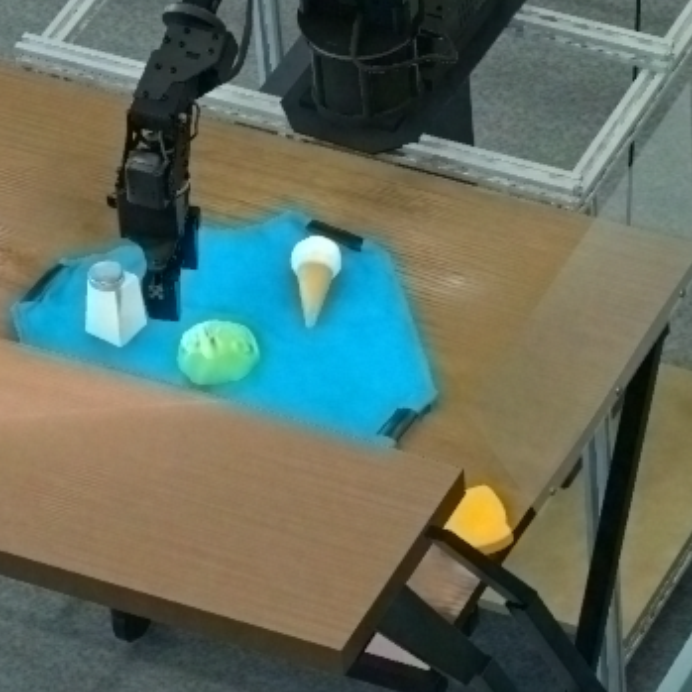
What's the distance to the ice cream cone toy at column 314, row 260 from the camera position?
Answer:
Around 4.57 metres.
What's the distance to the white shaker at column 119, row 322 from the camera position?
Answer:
Around 4.54 metres.
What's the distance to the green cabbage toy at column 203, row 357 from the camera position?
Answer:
Around 4.51 metres.
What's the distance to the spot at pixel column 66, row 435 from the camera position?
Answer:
Around 4.30 metres.
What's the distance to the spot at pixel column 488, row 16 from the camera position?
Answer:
Around 4.84 metres.
